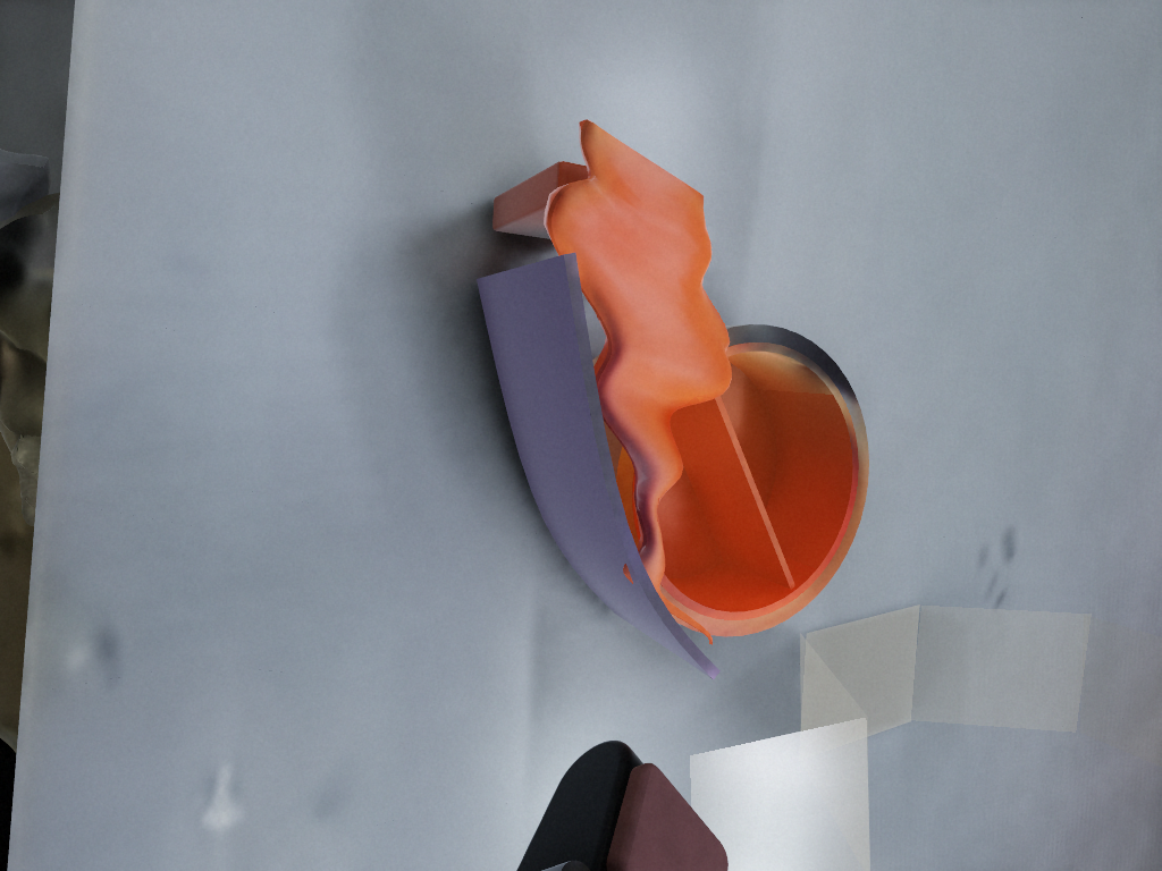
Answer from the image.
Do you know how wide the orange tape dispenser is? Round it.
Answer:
roughly 3 inches
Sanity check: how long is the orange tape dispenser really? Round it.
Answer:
6 inches, roughly.
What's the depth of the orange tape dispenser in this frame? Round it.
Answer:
I'd say 8 inches.
